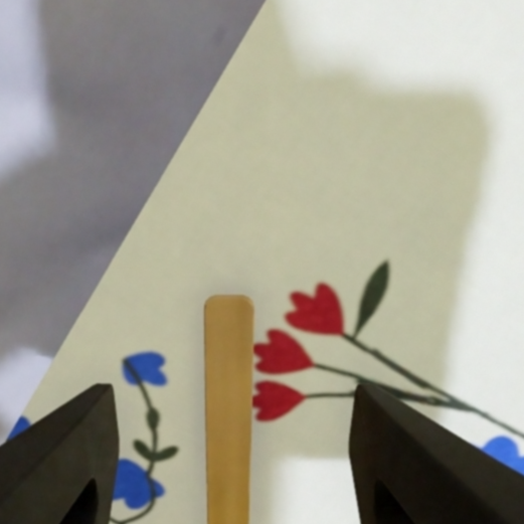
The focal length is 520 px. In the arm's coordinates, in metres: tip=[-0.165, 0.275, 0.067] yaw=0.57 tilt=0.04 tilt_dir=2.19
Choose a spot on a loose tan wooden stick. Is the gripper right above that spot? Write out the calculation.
Loose tan wooden stick: at (232, 503)
Where the gripper would land: (233, 371)
Offset right in the image ≈ 0.000 m
Offset up in the image ≈ -0.034 m
Image right, in the arm's axes = (cos(yaw), sin(yaw)) = (cos(0.57), sin(0.57)) = (0.842, 0.540)
Image up, in the arm's axes = (-sin(yaw), cos(yaw)) = (-0.540, 0.842)
Move = offset right × image right + offset up × image up = 0.000 × (0.842, 0.540) + (-0.034) × (-0.540, 0.842) = (0.018, -0.029) m
Target = tip + move = (-0.165, 0.275) + (0.018, -0.029) = (-0.147, 0.246) m
Distance to move = √(0.018² + (-0.029)²) = 0.034 m
Lined up (within 0.02 m)? 0.034 ≥ 0.02, so no
